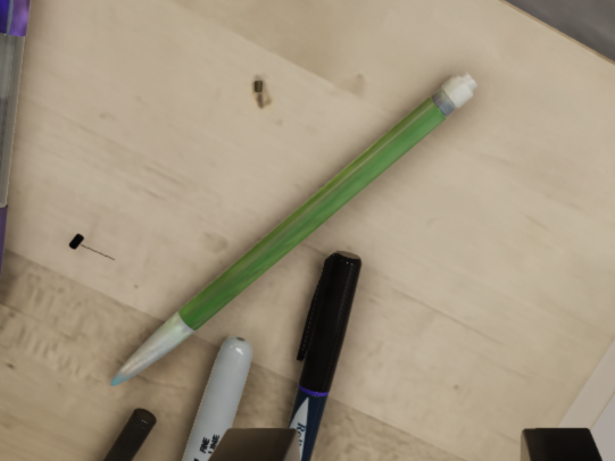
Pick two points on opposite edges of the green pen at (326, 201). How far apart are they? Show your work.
Physical size ≈ 14.9 cm
Edge pixels: (111, 385), (471, 78)
Apparent size = √((471 - 111)² + (385 - 78)²) = 473 px
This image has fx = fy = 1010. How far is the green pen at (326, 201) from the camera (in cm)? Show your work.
Depth = focal length · physical size / apparent size = 1010 · 14.9 / 473 = 31.8 cm
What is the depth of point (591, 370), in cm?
33.7
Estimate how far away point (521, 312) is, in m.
0.329
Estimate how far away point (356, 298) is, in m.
0.326
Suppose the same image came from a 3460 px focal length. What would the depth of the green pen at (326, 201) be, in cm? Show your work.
Depth = focal length · physical size / apparent size = 3460 · 14.9 / 473 = 109.0 cm
